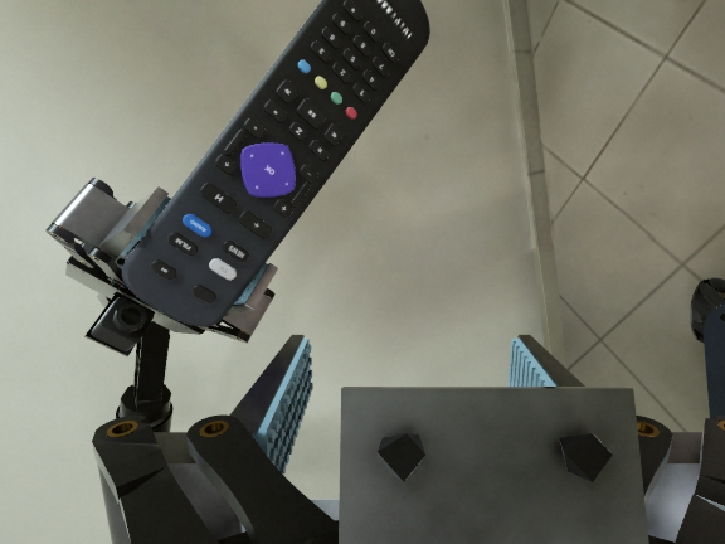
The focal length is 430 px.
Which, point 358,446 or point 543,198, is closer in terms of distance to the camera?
point 358,446

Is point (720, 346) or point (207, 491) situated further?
point (720, 346)

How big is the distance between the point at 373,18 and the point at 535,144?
1.138 metres

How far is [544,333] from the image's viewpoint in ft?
4.234

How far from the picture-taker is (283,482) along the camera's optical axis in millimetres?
79

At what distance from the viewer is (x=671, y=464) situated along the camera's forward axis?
0.087 m

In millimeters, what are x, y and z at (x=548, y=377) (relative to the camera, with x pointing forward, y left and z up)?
(128, -57, -32)

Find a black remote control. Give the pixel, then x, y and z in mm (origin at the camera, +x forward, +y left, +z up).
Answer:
(244, 163), at (192, 51, 48)

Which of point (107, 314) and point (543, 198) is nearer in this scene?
point (107, 314)

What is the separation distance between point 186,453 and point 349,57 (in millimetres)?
182

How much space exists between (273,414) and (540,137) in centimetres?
129.8

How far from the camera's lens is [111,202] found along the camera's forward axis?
0.232 metres

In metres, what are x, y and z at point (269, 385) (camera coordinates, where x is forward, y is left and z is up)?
(0.126, 0.027, -0.033)

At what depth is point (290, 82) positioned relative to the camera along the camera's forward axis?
0.642 ft

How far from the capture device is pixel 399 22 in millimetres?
216

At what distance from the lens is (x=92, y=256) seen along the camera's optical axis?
0.228 metres

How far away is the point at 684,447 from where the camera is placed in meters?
0.092

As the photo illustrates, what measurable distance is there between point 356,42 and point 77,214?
16.2 cm
